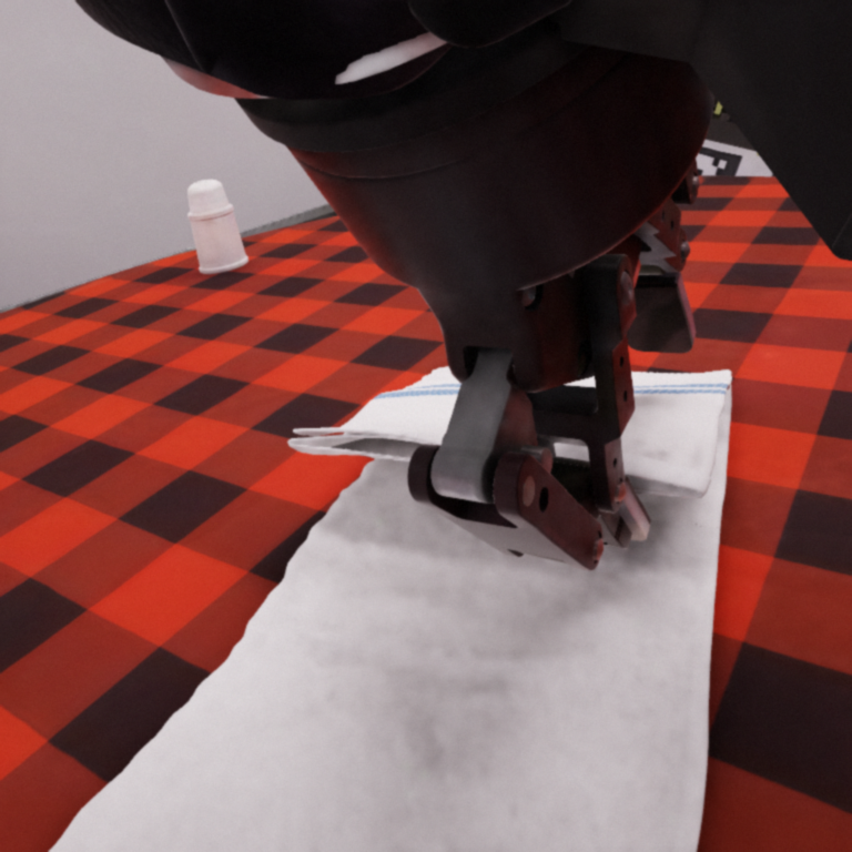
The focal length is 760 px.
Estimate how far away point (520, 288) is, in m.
0.134
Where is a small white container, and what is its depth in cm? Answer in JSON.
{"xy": [209, 231], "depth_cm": 63.8}
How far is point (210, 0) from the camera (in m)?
0.079
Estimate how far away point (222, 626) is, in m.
0.250
